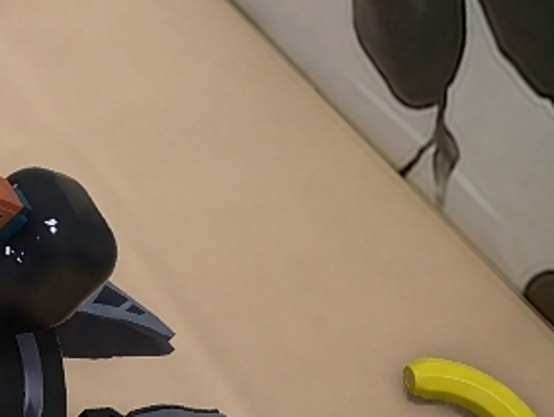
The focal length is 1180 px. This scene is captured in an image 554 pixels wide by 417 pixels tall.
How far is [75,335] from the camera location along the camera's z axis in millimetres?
391

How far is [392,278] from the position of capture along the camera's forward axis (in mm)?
580

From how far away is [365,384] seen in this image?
53.7 cm

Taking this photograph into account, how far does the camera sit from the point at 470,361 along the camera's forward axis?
0.56 metres

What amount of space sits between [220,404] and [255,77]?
205 millimetres

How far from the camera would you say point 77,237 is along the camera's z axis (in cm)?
28.2

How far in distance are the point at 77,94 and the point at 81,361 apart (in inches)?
6.24

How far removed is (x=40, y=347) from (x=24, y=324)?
2.1 centimetres

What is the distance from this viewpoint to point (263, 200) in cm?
59.1

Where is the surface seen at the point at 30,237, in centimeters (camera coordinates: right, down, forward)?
(-5.8, 0.7, 27.8)

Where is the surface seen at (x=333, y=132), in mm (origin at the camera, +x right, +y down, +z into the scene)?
(30, -40, 633)

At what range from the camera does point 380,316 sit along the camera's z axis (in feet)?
1.85

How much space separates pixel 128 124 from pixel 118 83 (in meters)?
0.03

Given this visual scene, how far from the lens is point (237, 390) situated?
20.41 inches
